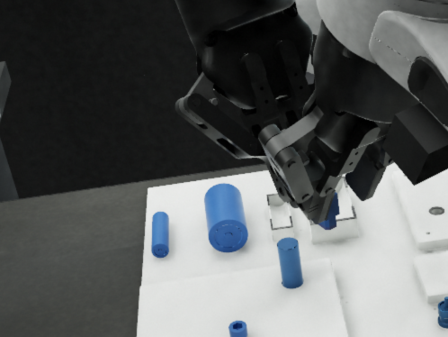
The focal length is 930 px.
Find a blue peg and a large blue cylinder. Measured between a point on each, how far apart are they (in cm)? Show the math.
Blue peg: pixel (293, 269), depth ≈ 69.4 cm
Large blue cylinder: pixel (232, 221), depth ≈ 76.0 cm
Offset in the image plane ≈ 5.7 cm
Depth offset = 76.0 - 69.4 = 6.6 cm
Total distance = √(offset in the image plane² + depth offset²) = √(5.7² + 6.6²) = 8.7 cm
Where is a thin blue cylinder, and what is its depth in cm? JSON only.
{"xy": [156, 247], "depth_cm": 77.6}
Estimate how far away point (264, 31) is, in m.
0.613
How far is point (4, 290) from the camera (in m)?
0.780
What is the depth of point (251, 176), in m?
0.875
